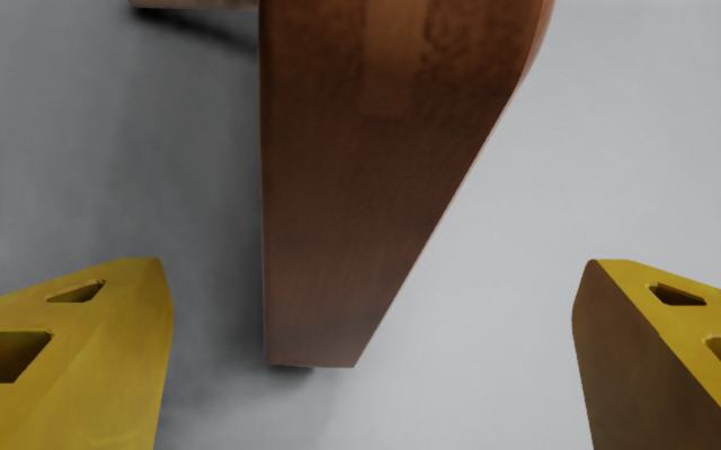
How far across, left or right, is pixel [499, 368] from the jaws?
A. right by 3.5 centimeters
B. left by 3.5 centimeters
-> A
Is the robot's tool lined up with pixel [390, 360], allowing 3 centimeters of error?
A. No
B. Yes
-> A
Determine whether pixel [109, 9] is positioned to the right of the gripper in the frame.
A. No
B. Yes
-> A
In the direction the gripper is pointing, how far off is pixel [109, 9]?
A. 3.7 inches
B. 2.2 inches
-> A
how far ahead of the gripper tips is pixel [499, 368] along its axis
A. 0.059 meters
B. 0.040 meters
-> B
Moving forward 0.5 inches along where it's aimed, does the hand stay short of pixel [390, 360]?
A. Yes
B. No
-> A
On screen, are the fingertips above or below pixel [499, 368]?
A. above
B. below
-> A
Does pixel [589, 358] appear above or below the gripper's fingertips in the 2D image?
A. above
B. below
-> B
